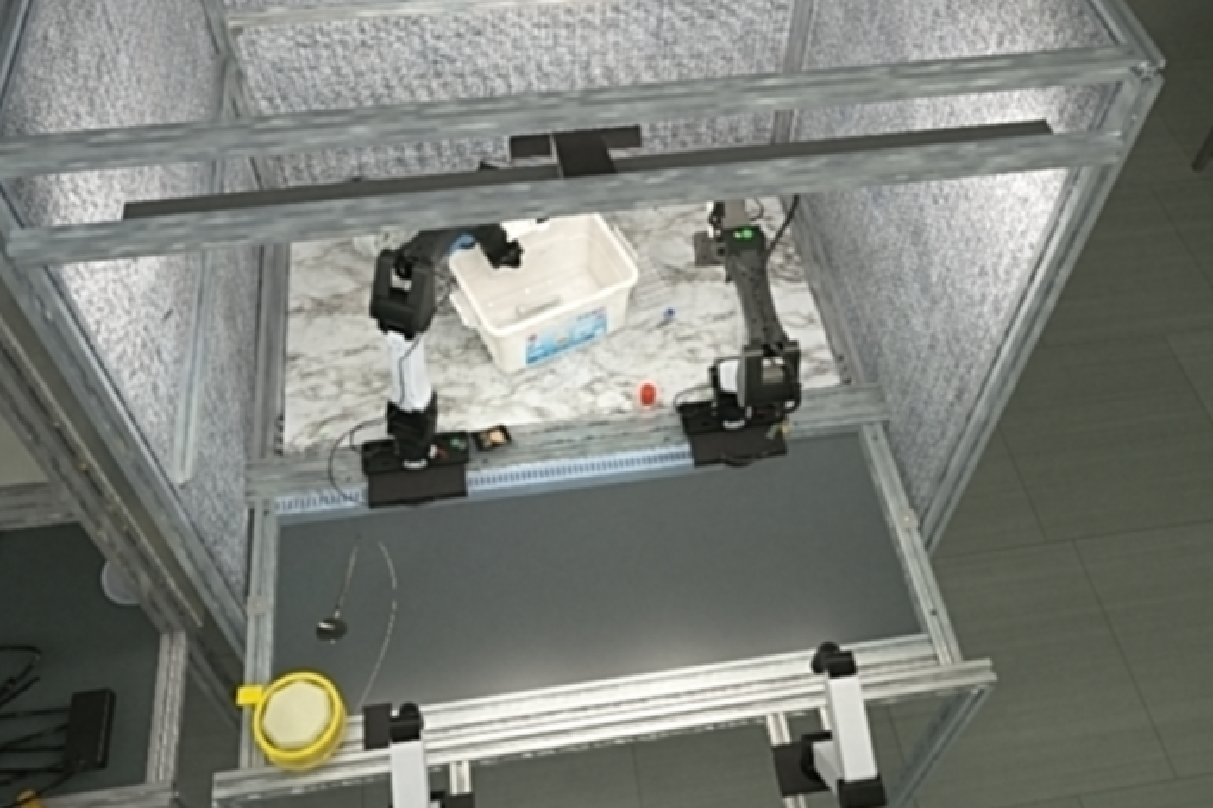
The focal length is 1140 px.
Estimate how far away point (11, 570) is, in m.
1.998
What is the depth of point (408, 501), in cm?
209.3
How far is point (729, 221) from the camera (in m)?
1.984
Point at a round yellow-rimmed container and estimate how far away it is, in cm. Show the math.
Pixel: (309, 732)
Edges: (277, 680), (319, 764)
Apparent size = √((319 - 277)² + (764 - 680)²) = 94 px
Physical size ≈ 14.6 cm
Distance = focal length · physical size / apparent size = 1140 · 14.6 / 94 = 177.1 cm
